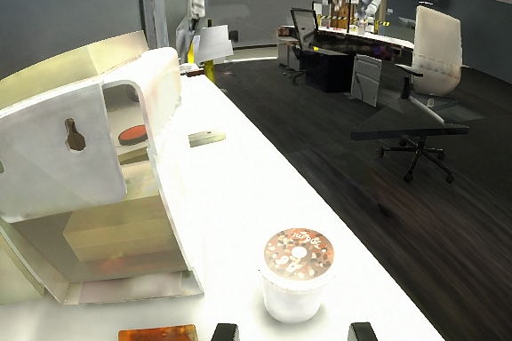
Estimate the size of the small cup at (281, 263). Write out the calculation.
Physical size ≈ 4.3 cm
Endpoints: (255, 249), (327, 288)
Size in the image = √((327 − 255)² + (288 − 249)²) = 82 px
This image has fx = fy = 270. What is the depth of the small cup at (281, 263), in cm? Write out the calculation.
Depth = focal length × physical size ÷ size in the image = 270 × 4.3 ÷ 82 = 14.2 cm
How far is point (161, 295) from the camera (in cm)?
16.2
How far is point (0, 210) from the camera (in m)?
0.087
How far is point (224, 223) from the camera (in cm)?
22.5
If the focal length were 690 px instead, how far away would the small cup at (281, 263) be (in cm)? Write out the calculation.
Depth = focal length × physical size ÷ size in the image = 690 × 4.3 ÷ 82 = 36.2 cm
